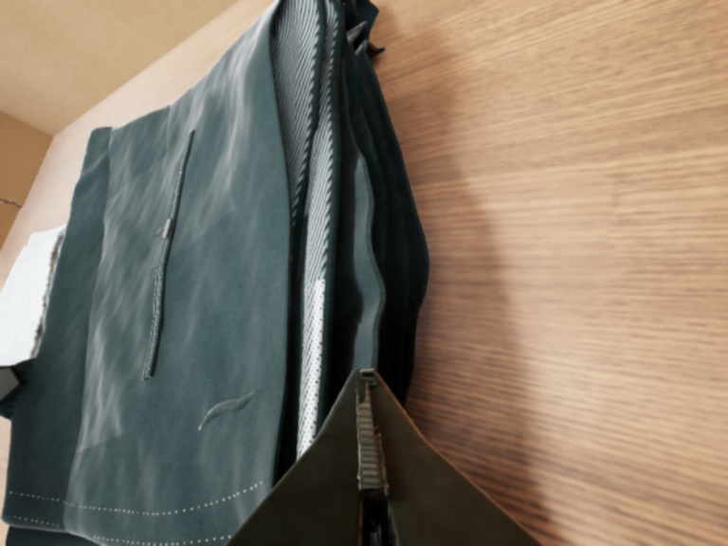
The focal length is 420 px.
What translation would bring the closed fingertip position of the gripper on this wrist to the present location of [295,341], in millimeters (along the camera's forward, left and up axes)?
(37, 22, 5)

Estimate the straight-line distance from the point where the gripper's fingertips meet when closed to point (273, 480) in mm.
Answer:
39

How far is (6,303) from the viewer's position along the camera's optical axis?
0.530 m

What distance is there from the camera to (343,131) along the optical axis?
0.174m

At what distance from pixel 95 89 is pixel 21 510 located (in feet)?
1.963

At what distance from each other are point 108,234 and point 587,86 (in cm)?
27.1

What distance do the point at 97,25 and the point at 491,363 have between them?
22.96 inches

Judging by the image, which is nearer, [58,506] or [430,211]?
[430,211]

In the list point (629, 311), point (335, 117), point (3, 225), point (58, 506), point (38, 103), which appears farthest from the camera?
point (3, 225)

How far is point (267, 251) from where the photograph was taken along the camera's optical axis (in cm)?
15.5

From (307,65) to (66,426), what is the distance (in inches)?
8.80

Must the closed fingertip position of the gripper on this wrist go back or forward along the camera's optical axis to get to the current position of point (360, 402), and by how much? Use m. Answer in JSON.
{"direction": "back", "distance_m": 0.025}

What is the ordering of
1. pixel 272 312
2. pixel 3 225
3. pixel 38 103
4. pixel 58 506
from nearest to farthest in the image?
pixel 272 312 → pixel 58 506 → pixel 38 103 → pixel 3 225

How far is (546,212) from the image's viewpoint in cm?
14.7

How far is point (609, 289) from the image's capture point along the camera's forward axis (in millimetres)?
127

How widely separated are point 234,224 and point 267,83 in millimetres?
58

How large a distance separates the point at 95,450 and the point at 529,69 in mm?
260

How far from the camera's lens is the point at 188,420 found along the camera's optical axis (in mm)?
165

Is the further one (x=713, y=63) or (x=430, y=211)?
(x=430, y=211)

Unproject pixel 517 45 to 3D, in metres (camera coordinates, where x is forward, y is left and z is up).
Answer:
(0.179, -0.066, 0.098)

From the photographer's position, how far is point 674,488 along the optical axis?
0.103 metres

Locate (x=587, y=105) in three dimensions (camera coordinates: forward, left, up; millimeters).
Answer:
(150, -80, 60)

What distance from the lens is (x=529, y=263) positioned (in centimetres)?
14.5

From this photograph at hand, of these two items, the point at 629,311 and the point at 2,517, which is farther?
the point at 2,517

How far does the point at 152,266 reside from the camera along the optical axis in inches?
8.58

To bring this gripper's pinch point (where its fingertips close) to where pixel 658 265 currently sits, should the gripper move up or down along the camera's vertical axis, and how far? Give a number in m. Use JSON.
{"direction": "up", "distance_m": 0.030}

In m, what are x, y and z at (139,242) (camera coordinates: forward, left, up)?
(0.236, 0.127, 0.017)
